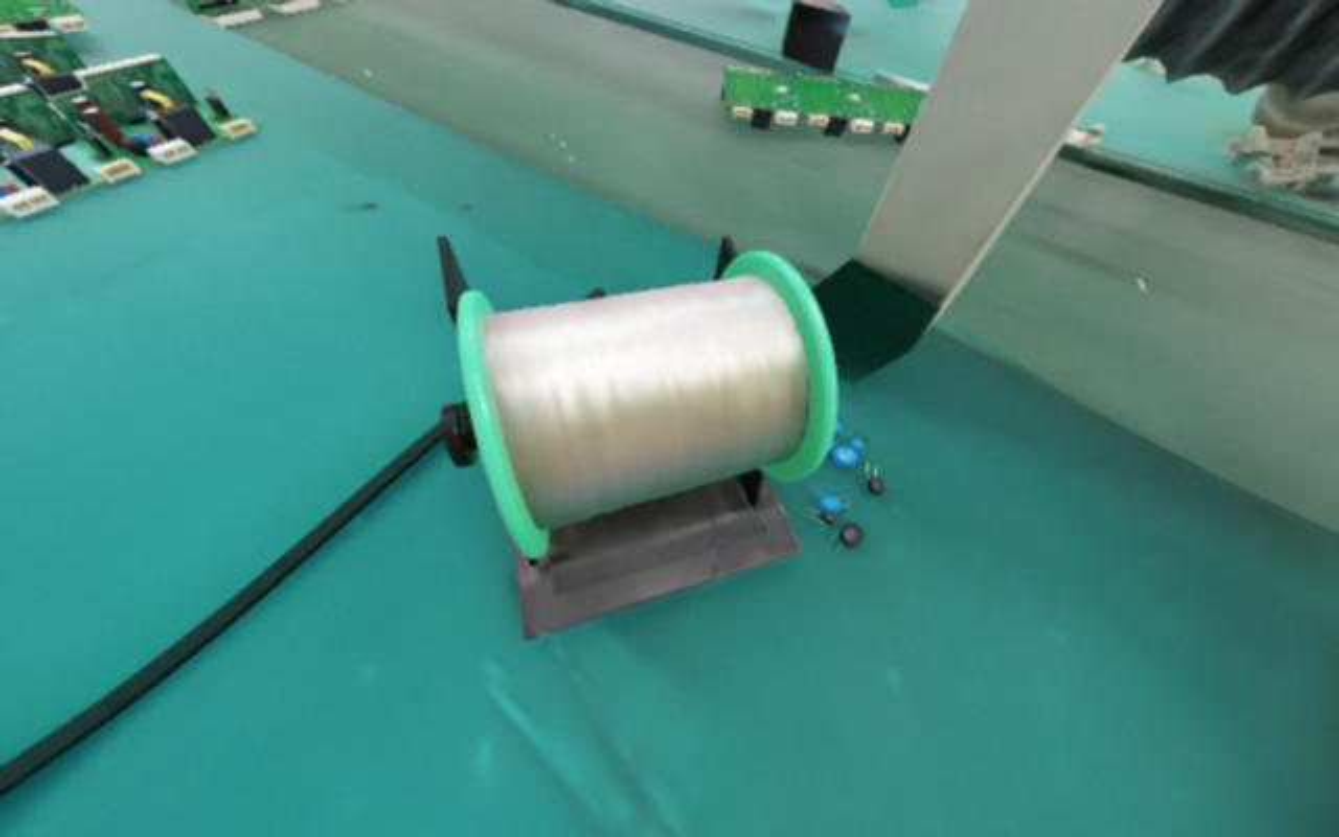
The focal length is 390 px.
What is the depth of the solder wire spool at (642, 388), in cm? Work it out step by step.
Actual size ≈ 6.6 cm
Endpoints: (475, 431), (830, 342)
Size in the image = √((830 - 475)² + (431 - 342)²) = 366 px
Depth = focal length × actual size / size in the image = 390 × 6.6 / 366 = 7.0 cm
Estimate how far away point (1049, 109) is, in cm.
9.4
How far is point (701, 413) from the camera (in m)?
0.08
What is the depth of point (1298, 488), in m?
0.19
